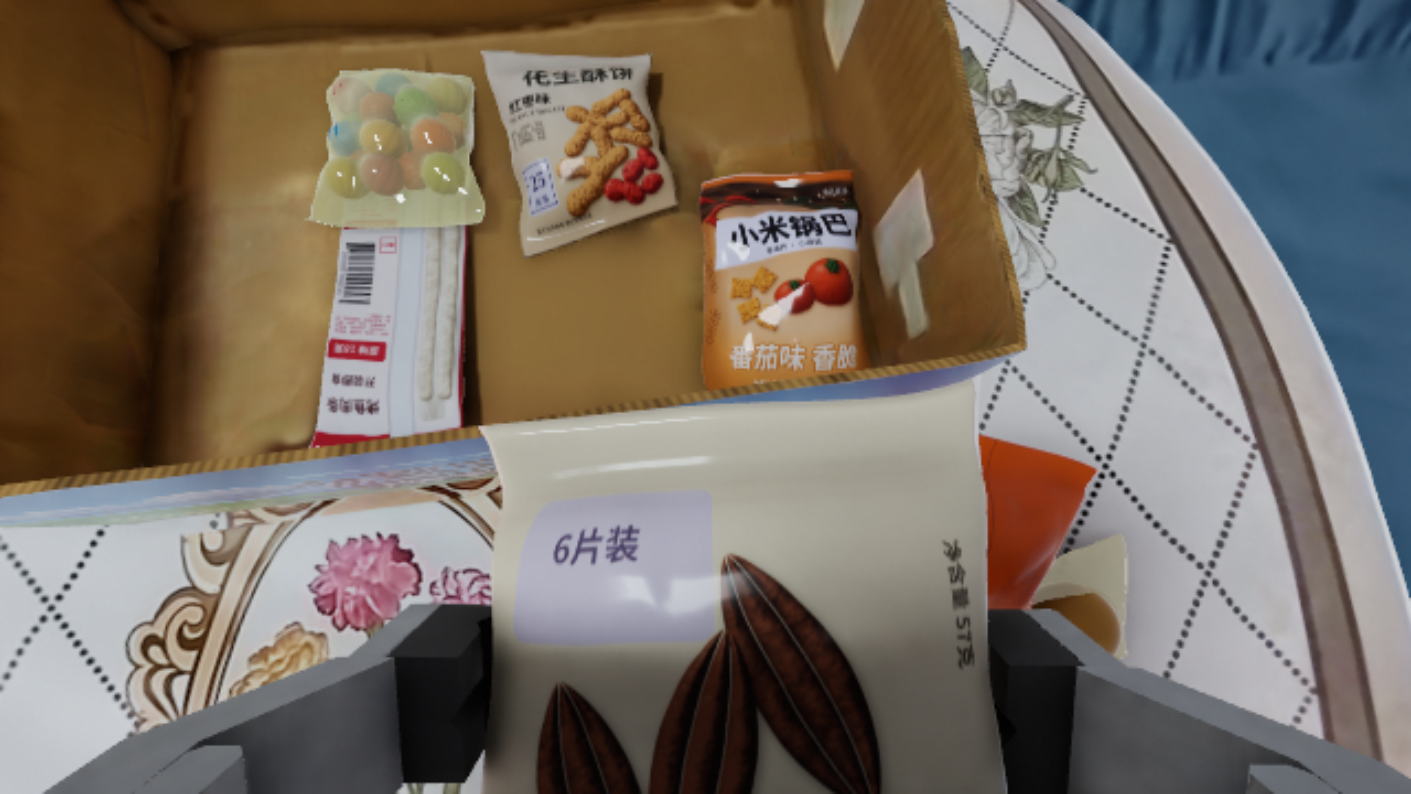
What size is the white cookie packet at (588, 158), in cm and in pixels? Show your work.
Actual size ≈ 9.0 cm
Edges: (567, 55), (603, 231)
Size in pixels = √((603 - 567)² + (231 - 55)²) = 180 px
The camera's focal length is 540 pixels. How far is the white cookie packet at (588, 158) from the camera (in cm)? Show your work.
Depth = focal length × actual size / size in pixels = 540 × 9.0 / 180 = 27.0 cm
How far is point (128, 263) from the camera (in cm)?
24.2
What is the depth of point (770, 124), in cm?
28.0
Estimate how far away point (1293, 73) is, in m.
0.705
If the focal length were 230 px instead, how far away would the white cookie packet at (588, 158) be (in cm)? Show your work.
Depth = focal length × actual size / size in pixels = 230 × 9.0 / 180 = 11.5 cm
